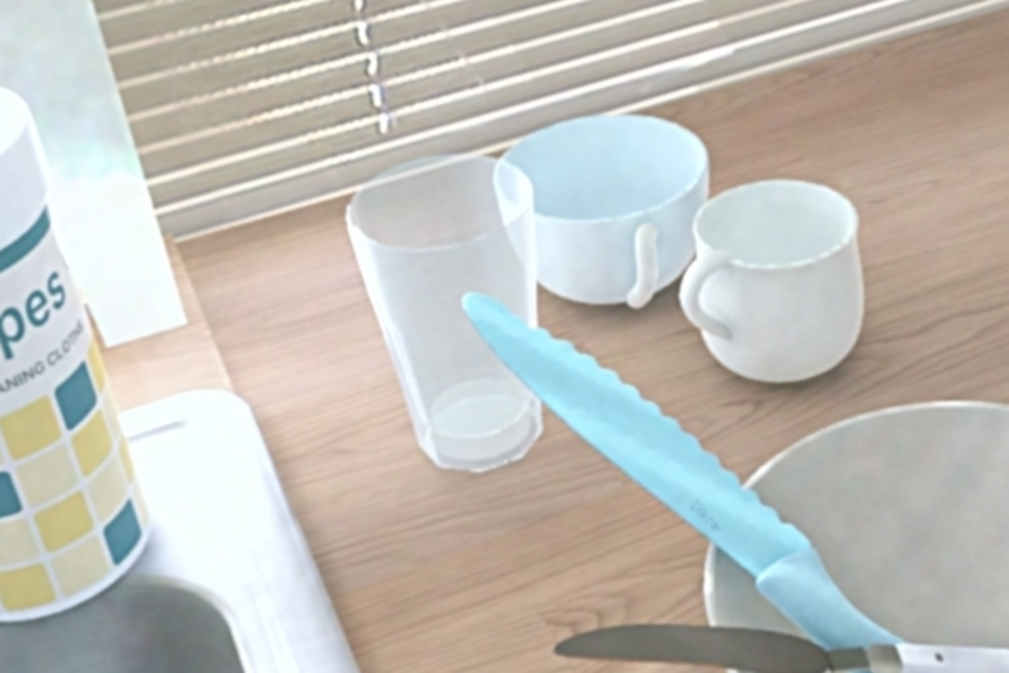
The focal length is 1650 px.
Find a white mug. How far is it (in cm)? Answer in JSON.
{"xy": [789, 295], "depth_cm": 79.9}
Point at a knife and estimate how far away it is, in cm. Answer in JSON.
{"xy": [682, 648], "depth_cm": 55.7}
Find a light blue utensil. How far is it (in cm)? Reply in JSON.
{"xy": [667, 477], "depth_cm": 62.5}
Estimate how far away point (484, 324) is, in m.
0.635
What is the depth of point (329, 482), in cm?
79.4
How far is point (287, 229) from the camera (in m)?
0.994
